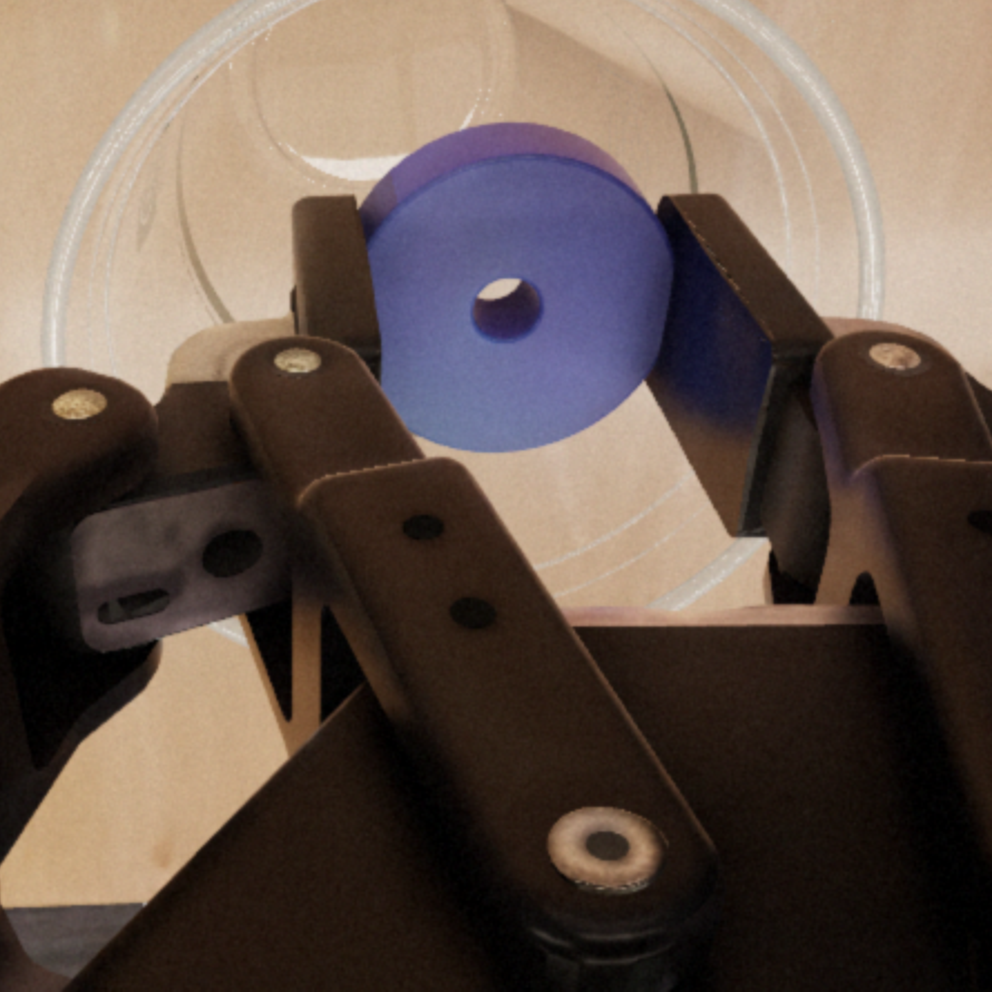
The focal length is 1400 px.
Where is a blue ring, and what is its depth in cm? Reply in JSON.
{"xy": [600, 270], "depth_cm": 15.2}
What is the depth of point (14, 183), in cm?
25.6
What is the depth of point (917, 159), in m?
0.262
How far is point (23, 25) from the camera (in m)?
0.241
